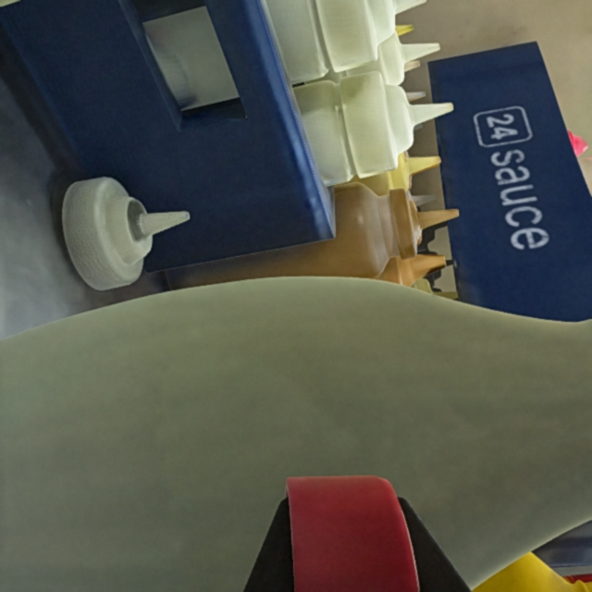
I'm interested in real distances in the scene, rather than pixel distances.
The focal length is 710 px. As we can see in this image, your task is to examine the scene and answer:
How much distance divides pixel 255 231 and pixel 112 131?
93mm

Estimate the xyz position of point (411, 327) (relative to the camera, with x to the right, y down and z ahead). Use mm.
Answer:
(27, 7, 166)

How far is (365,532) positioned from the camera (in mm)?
81

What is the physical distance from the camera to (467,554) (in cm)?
15.5

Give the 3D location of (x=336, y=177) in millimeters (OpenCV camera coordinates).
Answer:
(22, -66, 392)

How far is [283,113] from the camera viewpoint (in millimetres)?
339

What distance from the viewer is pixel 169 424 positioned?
170 mm

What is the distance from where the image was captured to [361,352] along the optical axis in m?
0.164

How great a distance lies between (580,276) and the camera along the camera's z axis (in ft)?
1.676

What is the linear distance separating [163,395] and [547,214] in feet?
1.529

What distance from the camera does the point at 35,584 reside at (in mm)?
171

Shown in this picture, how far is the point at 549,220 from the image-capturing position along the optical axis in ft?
1.839

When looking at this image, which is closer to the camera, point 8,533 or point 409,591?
point 409,591

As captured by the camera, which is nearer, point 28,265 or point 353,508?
point 353,508

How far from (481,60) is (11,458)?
694 mm

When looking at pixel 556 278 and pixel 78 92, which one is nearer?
pixel 78 92

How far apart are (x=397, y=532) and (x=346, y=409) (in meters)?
0.079
